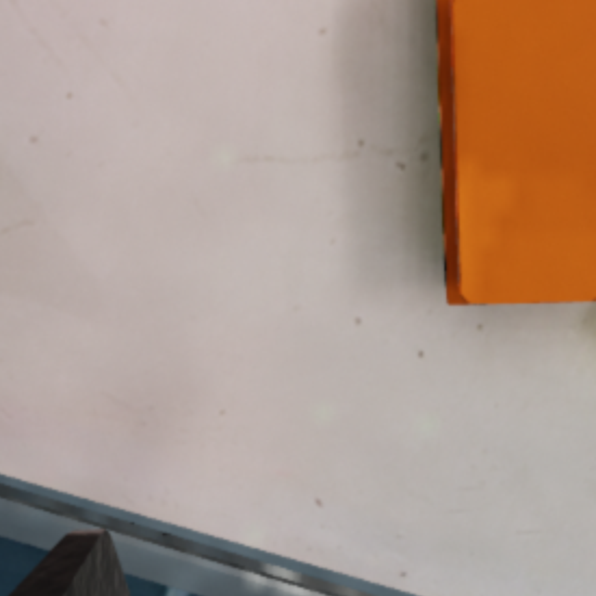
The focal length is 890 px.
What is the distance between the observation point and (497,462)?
208 millimetres

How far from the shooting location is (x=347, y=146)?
7.00 inches

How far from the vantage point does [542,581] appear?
22.1cm

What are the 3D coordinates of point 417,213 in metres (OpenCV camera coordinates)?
(0.025, -0.018, 0.182)

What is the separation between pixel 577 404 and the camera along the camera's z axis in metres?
0.20

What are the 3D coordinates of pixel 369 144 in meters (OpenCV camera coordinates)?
(0.015, -0.032, 0.177)

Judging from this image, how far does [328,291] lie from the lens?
19.3cm

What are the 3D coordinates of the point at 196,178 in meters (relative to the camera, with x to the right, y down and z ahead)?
(-0.021, -0.025, 0.185)

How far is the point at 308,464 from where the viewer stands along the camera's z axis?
21.4 cm

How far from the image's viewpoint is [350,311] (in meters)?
0.20

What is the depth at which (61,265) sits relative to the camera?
0.20 metres

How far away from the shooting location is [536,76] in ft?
0.47
